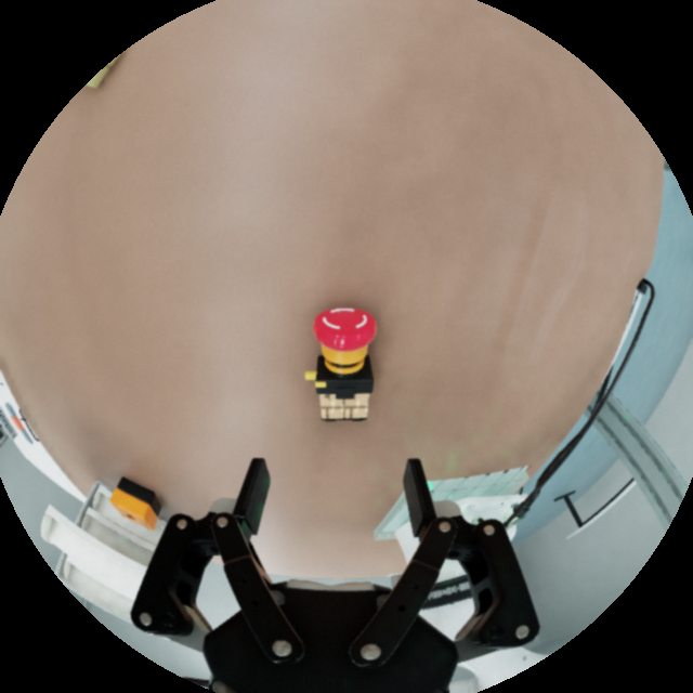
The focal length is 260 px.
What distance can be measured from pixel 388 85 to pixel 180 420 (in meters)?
0.342

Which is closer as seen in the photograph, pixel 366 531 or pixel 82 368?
pixel 82 368

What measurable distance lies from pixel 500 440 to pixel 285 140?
36.4 cm

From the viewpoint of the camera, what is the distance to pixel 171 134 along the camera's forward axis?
0.102 metres

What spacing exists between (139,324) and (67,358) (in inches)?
6.85

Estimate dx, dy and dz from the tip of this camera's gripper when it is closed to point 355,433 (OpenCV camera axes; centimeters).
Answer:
(1.5, 2.1, 10.3)

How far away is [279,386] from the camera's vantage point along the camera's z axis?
0.671 ft

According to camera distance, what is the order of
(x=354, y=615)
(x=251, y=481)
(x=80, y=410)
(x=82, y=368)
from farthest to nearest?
(x=80, y=410) → (x=82, y=368) → (x=251, y=481) → (x=354, y=615)

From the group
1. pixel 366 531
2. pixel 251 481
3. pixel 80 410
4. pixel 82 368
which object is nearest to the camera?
pixel 251 481

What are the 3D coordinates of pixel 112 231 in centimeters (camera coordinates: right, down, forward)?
(-18.9, -9.3, 12.8)

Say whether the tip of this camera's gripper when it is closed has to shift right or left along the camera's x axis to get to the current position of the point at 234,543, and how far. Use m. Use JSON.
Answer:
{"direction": "left", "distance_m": 0.037}

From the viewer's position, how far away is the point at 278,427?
229 millimetres

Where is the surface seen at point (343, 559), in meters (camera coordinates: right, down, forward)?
(-0.007, 0.537, 0.487)

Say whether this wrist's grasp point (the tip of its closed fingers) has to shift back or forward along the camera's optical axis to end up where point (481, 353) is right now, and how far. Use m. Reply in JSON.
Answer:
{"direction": "forward", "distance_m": 0.065}

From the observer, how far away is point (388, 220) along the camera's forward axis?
0.479 feet

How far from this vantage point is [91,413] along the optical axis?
224 millimetres

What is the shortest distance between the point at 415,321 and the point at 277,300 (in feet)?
0.325

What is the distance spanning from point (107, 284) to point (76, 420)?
1.005 feet

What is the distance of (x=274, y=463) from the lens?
0.849 feet

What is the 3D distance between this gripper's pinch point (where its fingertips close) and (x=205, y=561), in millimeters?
90

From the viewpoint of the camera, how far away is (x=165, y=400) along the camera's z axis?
211 mm

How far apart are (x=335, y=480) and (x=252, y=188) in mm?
301

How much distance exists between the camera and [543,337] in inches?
7.54

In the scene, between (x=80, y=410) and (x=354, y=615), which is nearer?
(x=354, y=615)

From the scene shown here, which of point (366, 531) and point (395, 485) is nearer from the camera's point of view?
point (395, 485)

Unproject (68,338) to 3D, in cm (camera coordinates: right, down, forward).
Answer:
(-32.2, -0.9, 16.8)

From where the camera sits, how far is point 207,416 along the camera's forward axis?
0.725ft
